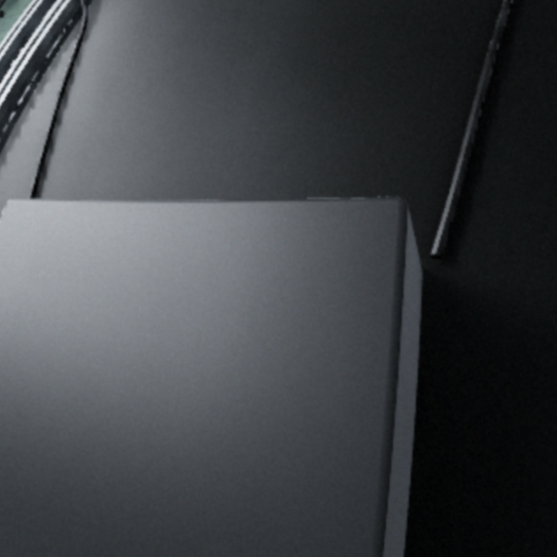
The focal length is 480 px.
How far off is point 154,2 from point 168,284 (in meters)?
0.371

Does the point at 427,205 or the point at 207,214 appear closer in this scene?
the point at 207,214

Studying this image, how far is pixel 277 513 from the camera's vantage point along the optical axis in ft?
0.475

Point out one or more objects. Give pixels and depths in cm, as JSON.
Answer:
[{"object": "wire", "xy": [438, 254], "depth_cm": 22.1}]

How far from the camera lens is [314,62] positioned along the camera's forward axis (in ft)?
1.010

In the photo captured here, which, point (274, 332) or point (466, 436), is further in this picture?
point (466, 436)

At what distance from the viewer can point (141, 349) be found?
7.25 inches

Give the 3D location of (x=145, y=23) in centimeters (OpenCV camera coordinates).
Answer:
(-14.0, -23.8, 40.7)

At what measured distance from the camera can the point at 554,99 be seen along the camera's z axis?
0.766 ft

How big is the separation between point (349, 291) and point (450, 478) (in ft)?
0.334

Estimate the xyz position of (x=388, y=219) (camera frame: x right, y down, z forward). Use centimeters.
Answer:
(4.0, -2.1, 16.8)

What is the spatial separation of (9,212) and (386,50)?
0.265m

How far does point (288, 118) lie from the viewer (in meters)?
0.295

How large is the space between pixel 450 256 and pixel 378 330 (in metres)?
0.092

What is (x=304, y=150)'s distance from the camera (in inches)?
11.06

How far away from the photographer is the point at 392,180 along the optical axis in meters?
0.253

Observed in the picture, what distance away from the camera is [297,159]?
280 mm

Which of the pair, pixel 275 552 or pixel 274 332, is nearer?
pixel 275 552
